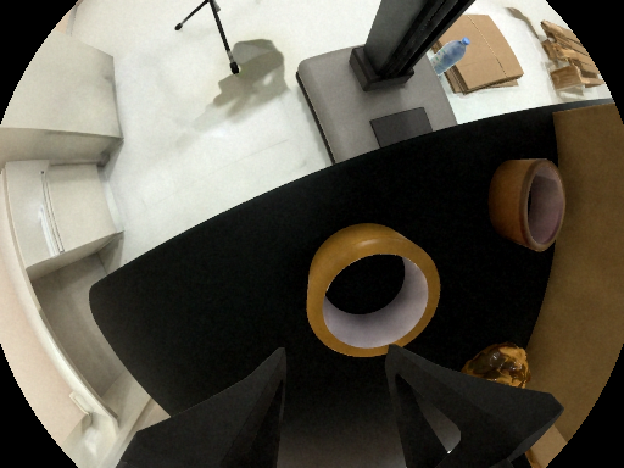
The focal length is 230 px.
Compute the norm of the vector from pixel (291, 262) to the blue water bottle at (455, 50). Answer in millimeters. 935
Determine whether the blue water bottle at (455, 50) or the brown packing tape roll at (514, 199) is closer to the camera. brown packing tape roll
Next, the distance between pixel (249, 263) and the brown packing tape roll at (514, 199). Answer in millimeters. 233
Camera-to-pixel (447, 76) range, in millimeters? 705
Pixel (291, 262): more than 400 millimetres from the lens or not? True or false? False.
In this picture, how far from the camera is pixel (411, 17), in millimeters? 241
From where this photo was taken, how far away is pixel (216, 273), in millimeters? 191
